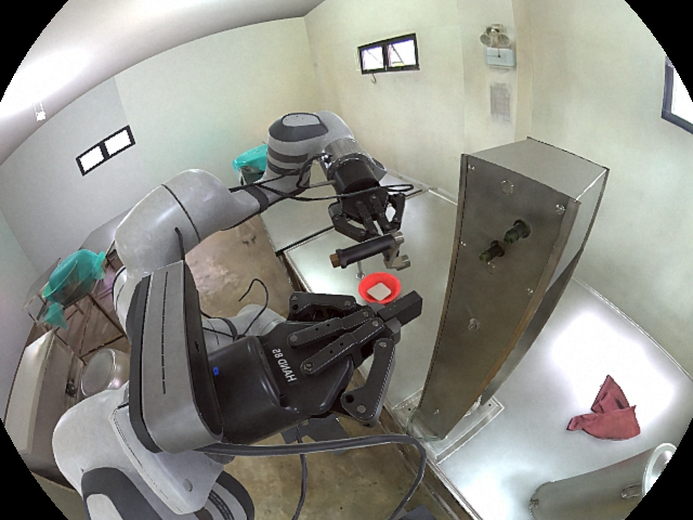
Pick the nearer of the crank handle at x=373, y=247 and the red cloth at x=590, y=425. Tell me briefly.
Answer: The crank handle, by the look of it.
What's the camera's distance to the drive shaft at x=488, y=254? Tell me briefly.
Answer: Roughly 230 millimeters from the viewpoint.
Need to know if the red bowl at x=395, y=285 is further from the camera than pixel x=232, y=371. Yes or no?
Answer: Yes
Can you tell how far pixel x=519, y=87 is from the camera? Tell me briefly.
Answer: It's about 1201 millimeters away.
